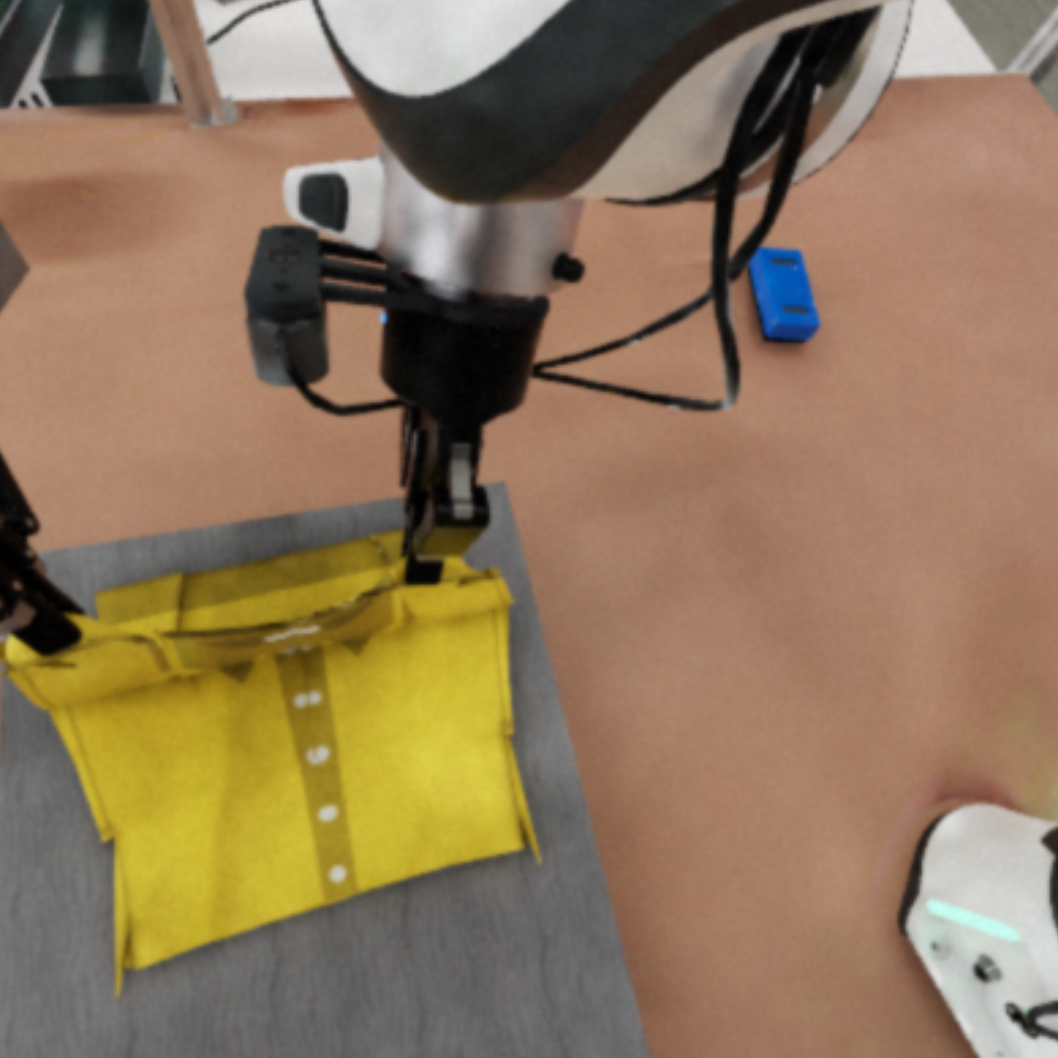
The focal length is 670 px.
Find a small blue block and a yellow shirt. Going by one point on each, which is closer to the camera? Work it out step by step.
Small blue block: pixel (790, 316), depth ~ 72.2 cm
Yellow shirt: pixel (382, 716), depth ~ 44.8 cm
Comparison: 44.8 < 72.2
Closer to the camera: yellow shirt
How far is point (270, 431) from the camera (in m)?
0.625
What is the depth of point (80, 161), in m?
0.707
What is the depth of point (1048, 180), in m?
0.942
